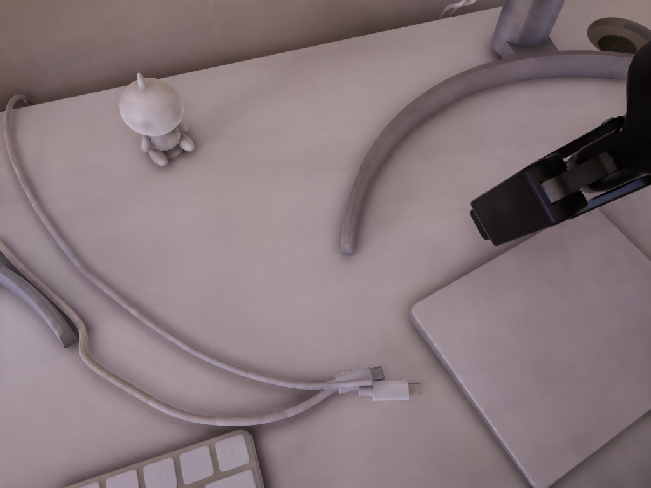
Which has more distance from the camera: the point at <176, 6> or the point at <1, 305>?
Answer:
the point at <176, 6>
checking depth order, the point at <411, 64> or the point at <290, 459> nearer the camera?
Answer:
the point at <290, 459>
Need depth of the point at <145, 395> from the camera. [centimetres]
Answer:
25.3 centimeters
Is the camera more than 11 centimeters away from the point at <357, 406>?
Answer:
yes
In this picture, how far from the camera is the point at <126, 485> in centimetres?
Answer:
24.1 centimeters
Any idea how far the point at <126, 485> is from the point at <357, 406> in centimetres?
Answer:
12.9 centimeters
